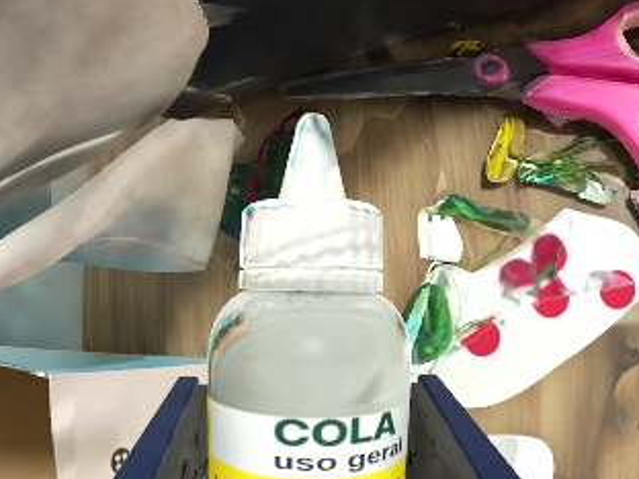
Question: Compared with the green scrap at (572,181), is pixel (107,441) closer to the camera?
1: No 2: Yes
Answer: 2

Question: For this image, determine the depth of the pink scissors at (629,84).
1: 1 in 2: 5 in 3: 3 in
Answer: 2

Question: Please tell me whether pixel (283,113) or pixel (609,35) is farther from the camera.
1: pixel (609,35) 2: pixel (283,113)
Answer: 2

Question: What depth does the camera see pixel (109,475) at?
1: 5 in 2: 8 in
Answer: 1

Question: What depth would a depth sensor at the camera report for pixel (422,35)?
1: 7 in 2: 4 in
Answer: 1

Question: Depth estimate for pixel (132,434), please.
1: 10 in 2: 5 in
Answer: 2

